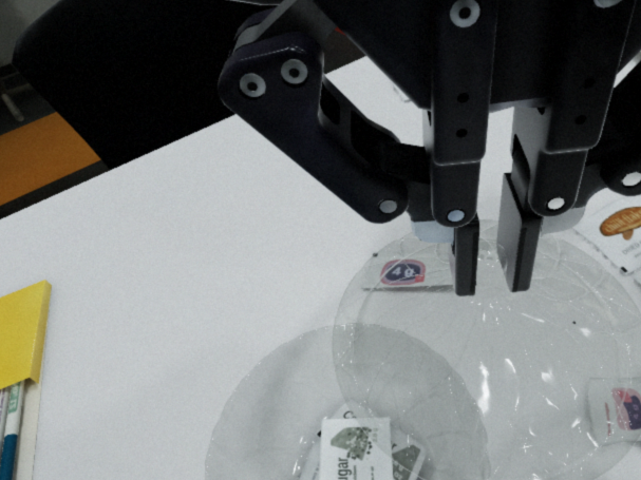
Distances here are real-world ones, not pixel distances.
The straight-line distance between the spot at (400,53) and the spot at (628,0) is 1.7 in.
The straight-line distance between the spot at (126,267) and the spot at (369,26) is 14.1 in.
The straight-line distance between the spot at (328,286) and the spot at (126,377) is 5.8 in.
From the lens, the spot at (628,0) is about 3.2 in away.
